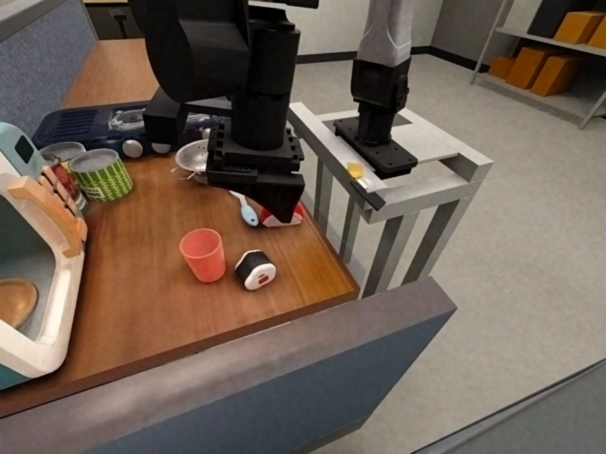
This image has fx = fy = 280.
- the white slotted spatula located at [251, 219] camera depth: 37.7 centimetres.
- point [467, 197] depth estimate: 57.5 centimetres.
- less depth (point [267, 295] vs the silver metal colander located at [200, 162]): Point [267, 295].
